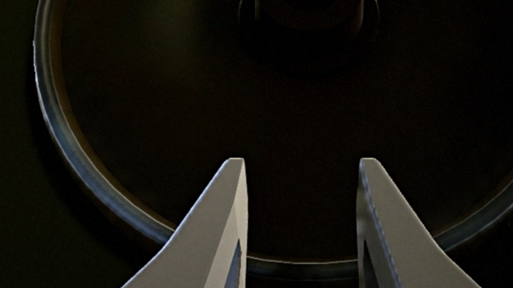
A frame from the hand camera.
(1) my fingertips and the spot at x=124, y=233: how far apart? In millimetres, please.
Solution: 57 mm
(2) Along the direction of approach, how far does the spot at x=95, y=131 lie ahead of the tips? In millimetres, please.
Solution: 38 mm
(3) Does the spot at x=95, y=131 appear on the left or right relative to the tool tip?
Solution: left
